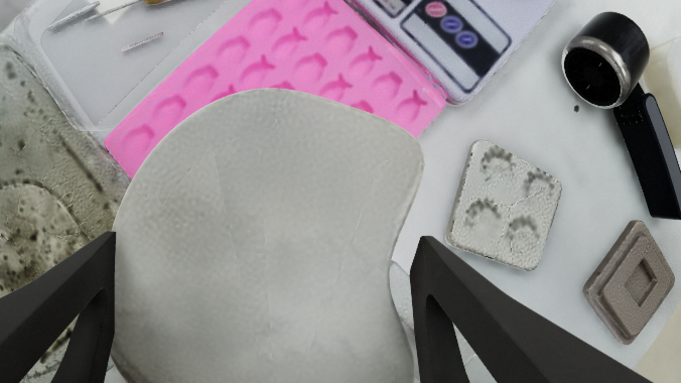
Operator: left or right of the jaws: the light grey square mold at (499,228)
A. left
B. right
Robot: B
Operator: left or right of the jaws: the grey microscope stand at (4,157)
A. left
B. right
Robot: A
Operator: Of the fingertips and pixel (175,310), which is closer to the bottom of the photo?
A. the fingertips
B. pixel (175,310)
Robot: B
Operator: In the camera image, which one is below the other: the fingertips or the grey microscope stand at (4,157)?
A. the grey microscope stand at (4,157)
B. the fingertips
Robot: B
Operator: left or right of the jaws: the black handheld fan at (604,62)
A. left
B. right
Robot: B
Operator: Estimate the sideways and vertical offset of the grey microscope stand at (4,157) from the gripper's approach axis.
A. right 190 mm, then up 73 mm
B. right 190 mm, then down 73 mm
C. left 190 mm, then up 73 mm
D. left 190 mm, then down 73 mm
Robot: D
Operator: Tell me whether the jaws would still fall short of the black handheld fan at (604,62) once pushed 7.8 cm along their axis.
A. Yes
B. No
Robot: A
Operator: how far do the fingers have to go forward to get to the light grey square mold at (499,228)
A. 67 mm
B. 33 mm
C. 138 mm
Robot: C
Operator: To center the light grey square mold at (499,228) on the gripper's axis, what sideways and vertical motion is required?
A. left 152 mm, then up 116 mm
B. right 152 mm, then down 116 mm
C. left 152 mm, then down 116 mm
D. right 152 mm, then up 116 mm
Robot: B
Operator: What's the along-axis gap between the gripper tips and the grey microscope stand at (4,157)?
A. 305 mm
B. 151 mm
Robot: B
